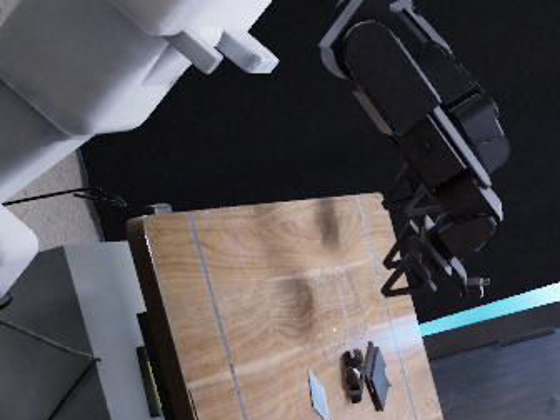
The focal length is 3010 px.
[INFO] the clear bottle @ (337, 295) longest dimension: 14 cm
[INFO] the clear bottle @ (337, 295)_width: 6 cm
